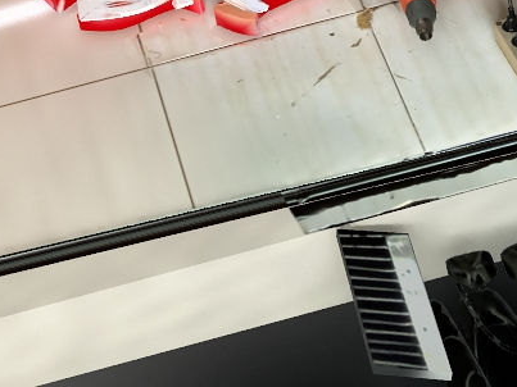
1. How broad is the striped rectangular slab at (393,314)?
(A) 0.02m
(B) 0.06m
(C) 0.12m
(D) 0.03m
(C) 0.12m
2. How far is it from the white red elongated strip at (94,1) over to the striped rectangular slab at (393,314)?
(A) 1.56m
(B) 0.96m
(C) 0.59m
(B) 0.96m
